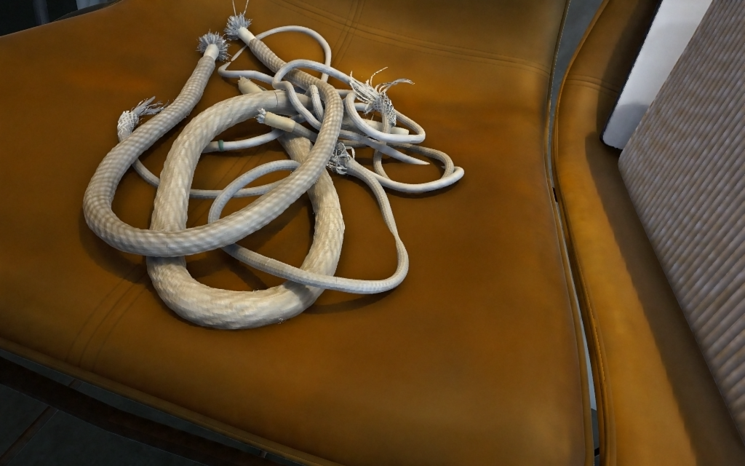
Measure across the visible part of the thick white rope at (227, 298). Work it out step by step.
Actual span ≈ 7.4 cm
Edge pixels: (152, 281), (297, 314)
Apparent span = sqrt((297 - 152)^2 + (314 - 281)^2) = 149 px
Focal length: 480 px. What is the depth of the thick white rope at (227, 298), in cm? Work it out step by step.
Distance from the camera = focal length * actual span / apparent span = 480 * 7.4 / 149 = 23.8 cm
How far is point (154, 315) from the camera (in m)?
0.236
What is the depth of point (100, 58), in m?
0.386
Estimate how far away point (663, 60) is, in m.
0.402
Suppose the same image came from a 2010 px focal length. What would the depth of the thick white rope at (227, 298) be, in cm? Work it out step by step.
Distance from the camera = focal length * actual span / apparent span = 2010 * 7.4 / 149 = 99.8 cm
